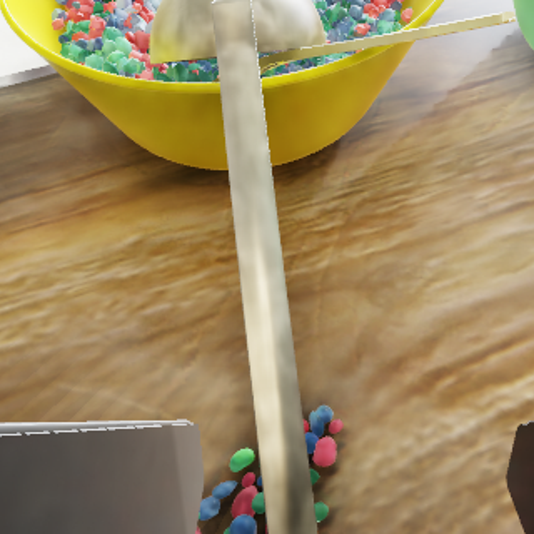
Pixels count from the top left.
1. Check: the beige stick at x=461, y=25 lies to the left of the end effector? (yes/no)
No
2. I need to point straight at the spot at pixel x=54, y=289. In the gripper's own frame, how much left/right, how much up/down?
The sideways and vertical offset from the gripper's axis to the spot at pixel x=54, y=289 is 0.098 metres to the left and 0.049 metres down.
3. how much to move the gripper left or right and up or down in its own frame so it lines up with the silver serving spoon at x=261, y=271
In the tool frame, pointing the fingers straight at the silver serving spoon at x=261, y=271 calls for a shift of 0.019 metres to the left and 0.017 metres down.
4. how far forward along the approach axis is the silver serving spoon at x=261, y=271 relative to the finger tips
0.084 metres ahead.
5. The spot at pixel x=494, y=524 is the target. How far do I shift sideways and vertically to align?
That's 0.047 metres to the right and 0.080 metres down.
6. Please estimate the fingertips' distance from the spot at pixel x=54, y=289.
About 0.169 metres from the spot at pixel x=54, y=289.
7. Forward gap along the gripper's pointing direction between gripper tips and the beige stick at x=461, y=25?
Around 0.108 metres forward.
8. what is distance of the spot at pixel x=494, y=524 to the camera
It's roughly 0.174 metres from the lens.
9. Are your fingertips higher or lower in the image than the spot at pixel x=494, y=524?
In the image, the fingertips appear higher than the spot at pixel x=494, y=524.
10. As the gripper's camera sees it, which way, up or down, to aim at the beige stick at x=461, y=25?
It's up.
